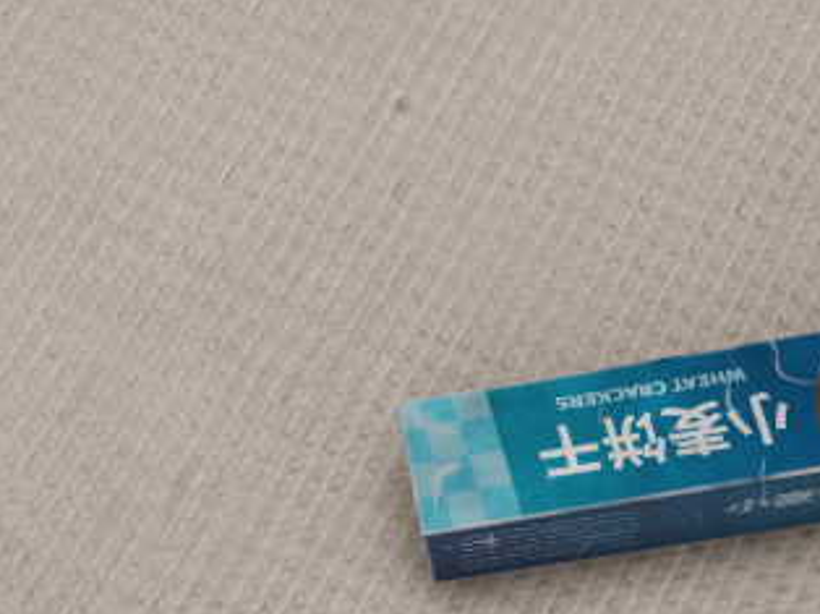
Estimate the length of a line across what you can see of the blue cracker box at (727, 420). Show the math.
Physical size ~ 6.1 cm
Opposite edges: (716, 350), (746, 532)
Apparent size = sqrt((746 - 716)**2 + (532 - 350)**2) = 184 px
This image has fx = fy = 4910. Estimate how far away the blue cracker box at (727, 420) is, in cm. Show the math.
Distance = focal length * physical size / apparent size = 4910 * 6.1 / 184 = 162.8 cm
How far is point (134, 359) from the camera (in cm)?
169.9
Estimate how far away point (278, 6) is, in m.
1.789
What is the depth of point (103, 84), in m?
1.772
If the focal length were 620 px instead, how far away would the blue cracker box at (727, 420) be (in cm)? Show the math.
Distance = focal length * physical size / apparent size = 620 * 6.1 / 184 = 20.6 cm
